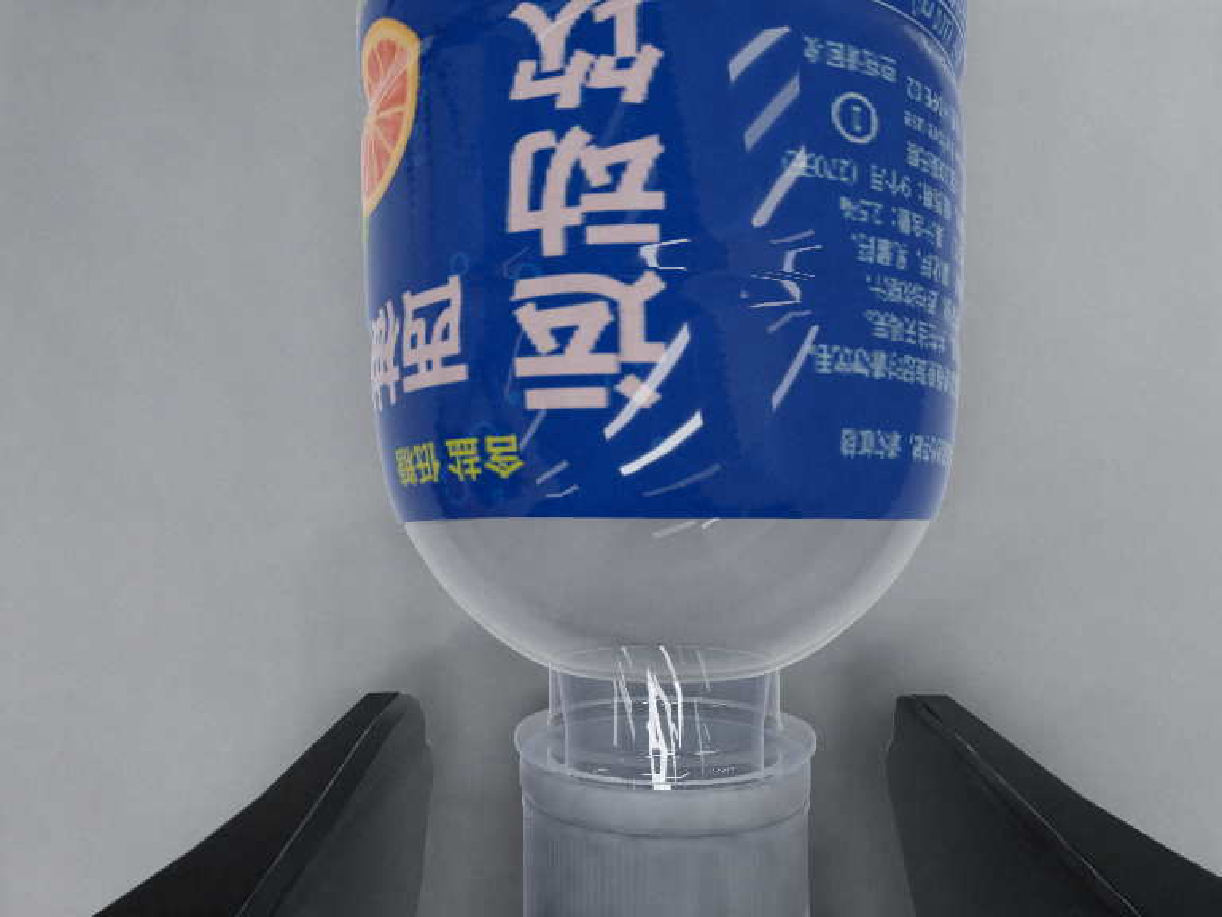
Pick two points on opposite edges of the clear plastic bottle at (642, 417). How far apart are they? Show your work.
Physical size ≈ 5.3 cm
Edge pixels: (375, 417), (956, 417)
Size in pixels = 956 - 375 = 581 px
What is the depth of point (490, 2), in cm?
6.7
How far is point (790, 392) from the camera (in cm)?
6.2
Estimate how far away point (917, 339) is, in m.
0.068
